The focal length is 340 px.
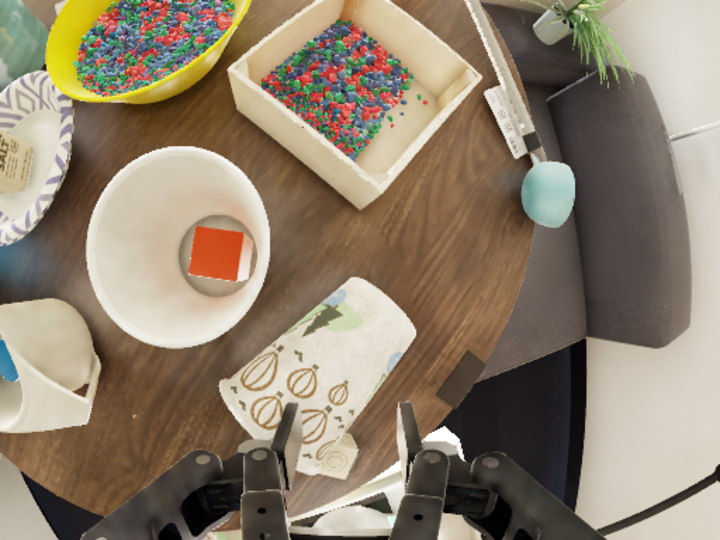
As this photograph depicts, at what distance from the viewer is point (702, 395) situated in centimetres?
76.0

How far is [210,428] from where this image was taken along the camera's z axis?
239 millimetres

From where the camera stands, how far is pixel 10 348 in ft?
0.384

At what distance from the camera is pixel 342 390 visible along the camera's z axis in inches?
7.39

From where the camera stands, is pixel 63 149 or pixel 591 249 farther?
pixel 591 249

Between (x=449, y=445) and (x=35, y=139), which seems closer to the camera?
(x=449, y=445)

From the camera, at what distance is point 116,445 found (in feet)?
0.717

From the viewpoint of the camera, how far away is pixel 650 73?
0.774 m

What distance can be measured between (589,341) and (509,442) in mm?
646

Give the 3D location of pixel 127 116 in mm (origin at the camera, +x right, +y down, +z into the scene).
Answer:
(-197, -130, 223)

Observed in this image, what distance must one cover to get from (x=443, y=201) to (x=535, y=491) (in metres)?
0.239

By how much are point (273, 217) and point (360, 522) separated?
1.572ft

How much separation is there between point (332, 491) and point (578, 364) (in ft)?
5.615

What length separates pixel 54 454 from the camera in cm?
20.1

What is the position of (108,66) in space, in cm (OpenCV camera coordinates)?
(-20.2, -16.4, 18.9)

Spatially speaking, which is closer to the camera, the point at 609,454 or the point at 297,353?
the point at 297,353

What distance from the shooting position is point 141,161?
12.6cm
